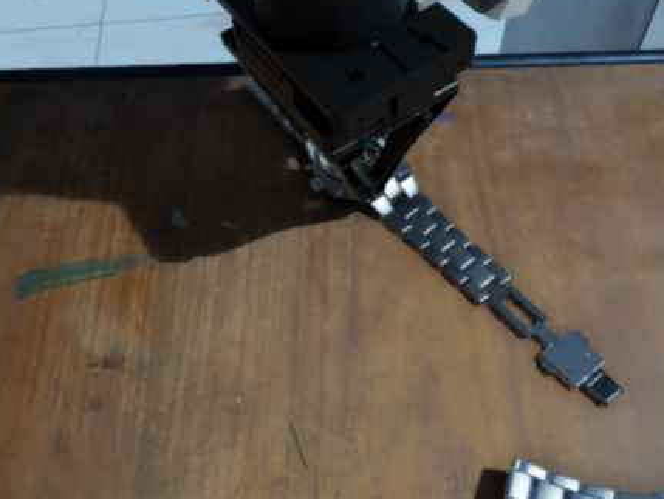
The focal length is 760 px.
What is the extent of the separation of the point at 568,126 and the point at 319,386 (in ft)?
0.627

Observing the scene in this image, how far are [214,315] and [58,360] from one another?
7.0cm

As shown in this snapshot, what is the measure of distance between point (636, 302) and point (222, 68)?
0.246 metres

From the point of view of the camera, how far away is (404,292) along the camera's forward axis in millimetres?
348

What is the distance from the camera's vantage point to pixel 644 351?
13.00 inches

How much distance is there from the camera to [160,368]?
0.331 metres

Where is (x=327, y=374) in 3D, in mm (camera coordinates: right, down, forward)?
(-2, 53, 328)

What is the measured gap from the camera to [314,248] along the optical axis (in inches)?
14.22

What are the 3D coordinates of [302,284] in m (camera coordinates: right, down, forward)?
(-0.014, 0.016, 0.351)

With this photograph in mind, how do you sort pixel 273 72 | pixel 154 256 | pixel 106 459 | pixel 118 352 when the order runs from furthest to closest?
pixel 154 256, pixel 118 352, pixel 106 459, pixel 273 72

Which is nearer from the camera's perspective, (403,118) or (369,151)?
(403,118)

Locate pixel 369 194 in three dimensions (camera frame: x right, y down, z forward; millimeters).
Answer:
(17, -26, 359)

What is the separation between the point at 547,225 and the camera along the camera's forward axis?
0.365m

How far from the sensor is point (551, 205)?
371 millimetres

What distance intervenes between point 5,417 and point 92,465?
1.78 inches

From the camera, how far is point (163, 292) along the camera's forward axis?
13.80 inches

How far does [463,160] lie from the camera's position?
0.387 m

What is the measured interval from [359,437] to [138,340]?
0.348 ft

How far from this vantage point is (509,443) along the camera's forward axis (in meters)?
0.310

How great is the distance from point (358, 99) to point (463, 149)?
0.472ft

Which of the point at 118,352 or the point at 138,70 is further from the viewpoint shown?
the point at 138,70

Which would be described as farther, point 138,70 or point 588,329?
point 138,70

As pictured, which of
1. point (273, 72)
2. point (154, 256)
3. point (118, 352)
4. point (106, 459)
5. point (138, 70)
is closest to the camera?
point (273, 72)
